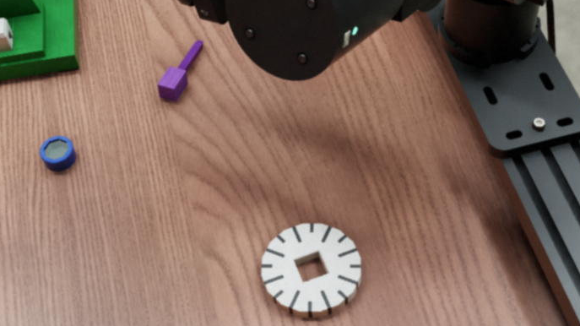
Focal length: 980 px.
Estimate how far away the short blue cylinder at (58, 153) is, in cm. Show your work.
Actual size ≈ 2.6 cm
Edge pixels: (50, 137), (66, 169)
Apparent size = √((66 - 50)² + (169 - 137)²) = 36 px
Distance from the camera = focal length × actual size / apparent size = 980 × 2.6 / 36 = 70.8 cm
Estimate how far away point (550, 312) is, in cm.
60.8
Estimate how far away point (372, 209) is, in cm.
66.4
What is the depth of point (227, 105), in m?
0.729
